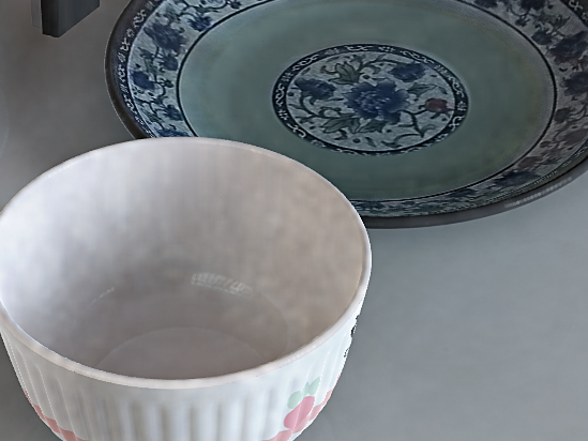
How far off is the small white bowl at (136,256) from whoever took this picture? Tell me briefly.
25.5 inches, roughly.

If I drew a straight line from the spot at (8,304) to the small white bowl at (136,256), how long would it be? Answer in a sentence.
It comes to 2.4 inches.

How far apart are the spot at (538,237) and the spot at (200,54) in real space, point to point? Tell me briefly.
Approximately 6.1 inches.

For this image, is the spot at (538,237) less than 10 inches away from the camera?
No.

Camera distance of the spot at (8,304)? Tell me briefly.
About 23.6 inches from the camera.

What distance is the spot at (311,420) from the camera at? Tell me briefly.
Somewhere near 23.4 inches.

